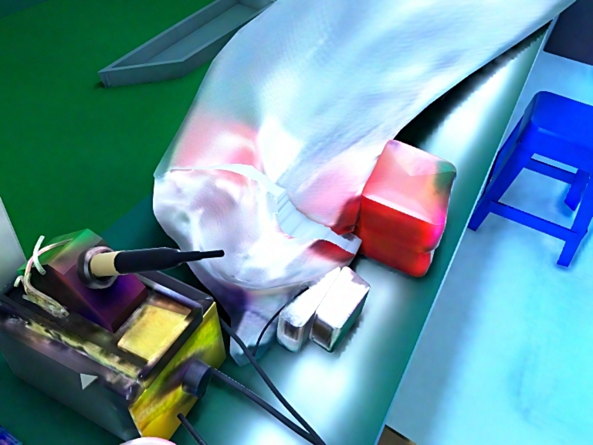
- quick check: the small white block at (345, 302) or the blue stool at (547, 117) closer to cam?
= small white block
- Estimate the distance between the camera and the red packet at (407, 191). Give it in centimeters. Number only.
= 57.8
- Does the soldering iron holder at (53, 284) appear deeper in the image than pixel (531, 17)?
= No.
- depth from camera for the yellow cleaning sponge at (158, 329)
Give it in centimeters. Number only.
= 40.7
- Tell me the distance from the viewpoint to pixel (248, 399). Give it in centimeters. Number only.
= 48.6
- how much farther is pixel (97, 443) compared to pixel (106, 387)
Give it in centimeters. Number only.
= 5.8
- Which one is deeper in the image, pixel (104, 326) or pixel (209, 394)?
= pixel (209, 394)
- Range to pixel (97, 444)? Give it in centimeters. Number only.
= 44.2
